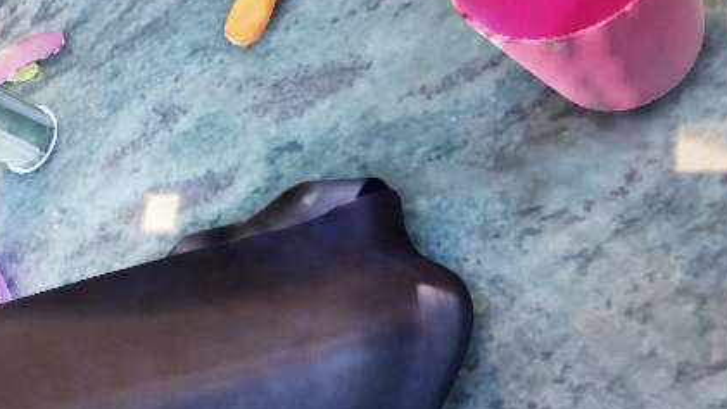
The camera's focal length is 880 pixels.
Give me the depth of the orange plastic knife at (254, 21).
About 17.7in
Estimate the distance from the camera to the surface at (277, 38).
About 17.7in
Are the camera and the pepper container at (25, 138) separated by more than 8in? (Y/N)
Y
